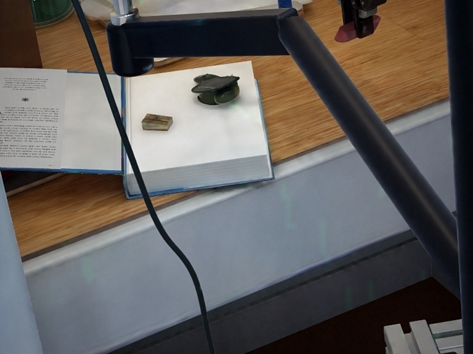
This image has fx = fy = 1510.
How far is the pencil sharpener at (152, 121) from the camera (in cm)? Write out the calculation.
Actual size ≈ 3.4 cm
Edges: (141, 121), (172, 123)
Apparent size = sqrt((172 - 141)^2 + (123 - 121)^2) = 31 px
Depth = focal length * actual size / apparent size = 1510 * 3.4 / 31 = 165.6 cm
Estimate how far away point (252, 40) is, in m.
0.931
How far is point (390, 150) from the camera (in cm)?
74.5
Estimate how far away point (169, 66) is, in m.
1.880
